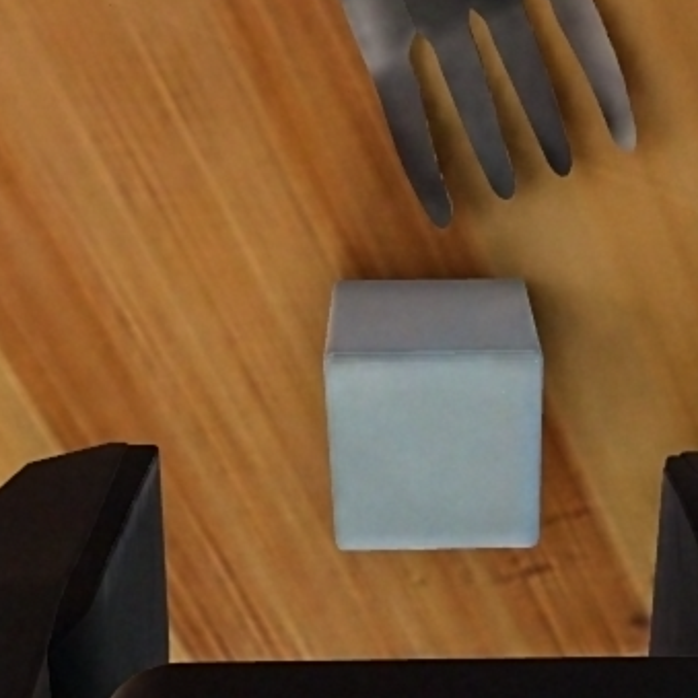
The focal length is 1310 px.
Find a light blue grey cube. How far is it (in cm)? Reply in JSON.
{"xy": [458, 357], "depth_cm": 14.0}
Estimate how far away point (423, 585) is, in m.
0.18
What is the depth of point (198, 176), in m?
0.16
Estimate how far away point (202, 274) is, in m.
0.16
